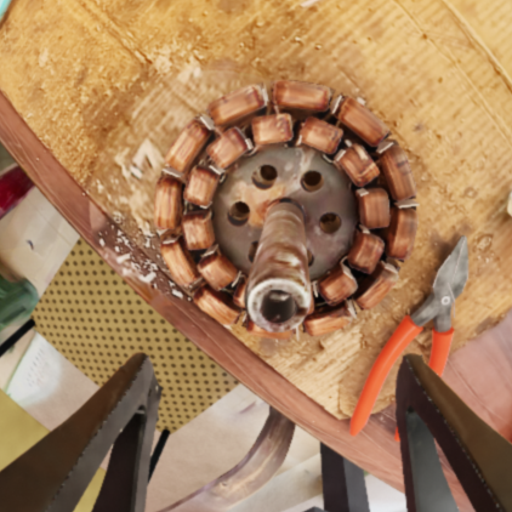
(1) Width across the copper wound motor stator at column 220, row 250, please.
Solution: 126 millimetres or so.
(2) What is the distance between the camera and the orange handled wire cutters at column 447, row 269?
Solution: Depth: 214 millimetres.
(3) Let me know the depth of the copper wound motor stator at column 220, row 250.
Solution: Maybe 180 millimetres.
